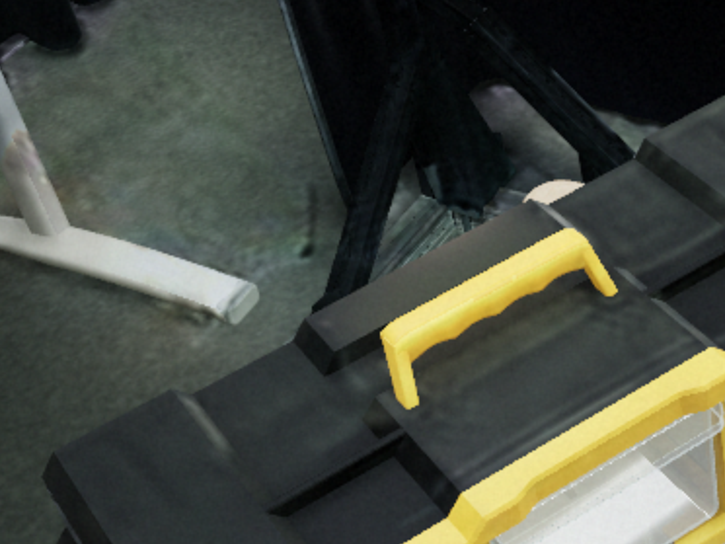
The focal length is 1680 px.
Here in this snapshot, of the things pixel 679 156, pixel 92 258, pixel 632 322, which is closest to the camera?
pixel 632 322

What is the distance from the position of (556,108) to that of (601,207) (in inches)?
51.59

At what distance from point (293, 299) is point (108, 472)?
1581 mm

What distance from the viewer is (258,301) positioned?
230.1 cm

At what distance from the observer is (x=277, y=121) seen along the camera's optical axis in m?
2.627

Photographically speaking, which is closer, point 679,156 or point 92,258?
point 679,156

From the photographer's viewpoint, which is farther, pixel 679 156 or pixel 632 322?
pixel 679 156

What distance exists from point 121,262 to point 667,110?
800 millimetres

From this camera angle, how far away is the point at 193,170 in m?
2.574

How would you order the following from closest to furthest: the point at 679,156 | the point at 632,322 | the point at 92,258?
1. the point at 632,322
2. the point at 679,156
3. the point at 92,258

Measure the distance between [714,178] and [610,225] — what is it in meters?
0.053

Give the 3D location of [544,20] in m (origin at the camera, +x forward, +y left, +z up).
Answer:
(2.443, -0.265, 0.365)

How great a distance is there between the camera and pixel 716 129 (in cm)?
80.5

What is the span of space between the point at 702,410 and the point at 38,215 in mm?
1845

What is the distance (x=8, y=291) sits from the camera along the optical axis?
2441 mm

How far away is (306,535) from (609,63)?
5.988 ft

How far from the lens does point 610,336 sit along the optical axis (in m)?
0.711

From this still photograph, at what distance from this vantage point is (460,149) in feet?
7.342

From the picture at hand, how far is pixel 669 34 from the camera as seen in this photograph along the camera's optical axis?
2.319 m

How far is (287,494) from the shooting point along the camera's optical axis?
683 mm

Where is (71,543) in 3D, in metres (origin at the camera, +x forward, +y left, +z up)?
(0.750, 0.128, -0.119)

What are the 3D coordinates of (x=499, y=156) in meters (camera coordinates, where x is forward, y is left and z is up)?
(2.300, -0.188, 0.158)

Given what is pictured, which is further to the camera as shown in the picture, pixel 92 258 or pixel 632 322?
pixel 92 258
